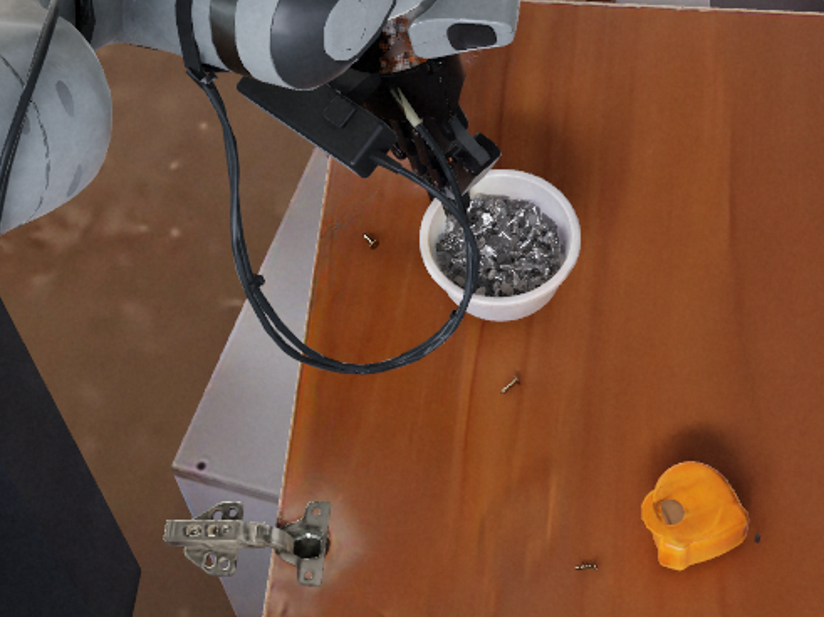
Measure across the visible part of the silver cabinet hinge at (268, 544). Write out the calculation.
Physical span ≈ 10.8 cm
Opposite edges: (167, 544), (325, 544)
Span in the image = 325 - 167 = 158 px
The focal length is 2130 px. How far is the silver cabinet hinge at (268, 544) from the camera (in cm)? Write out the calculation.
Distance from the camera = focal length · physical span / span in the image = 2130 · 10.8 / 158 = 145.6 cm
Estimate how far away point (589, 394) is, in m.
1.54
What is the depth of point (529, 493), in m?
1.50
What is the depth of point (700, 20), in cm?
171.7
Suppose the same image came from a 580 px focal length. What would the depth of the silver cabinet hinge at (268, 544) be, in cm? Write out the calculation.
Distance from the camera = focal length · physical span / span in the image = 580 · 10.8 / 158 = 39.6 cm
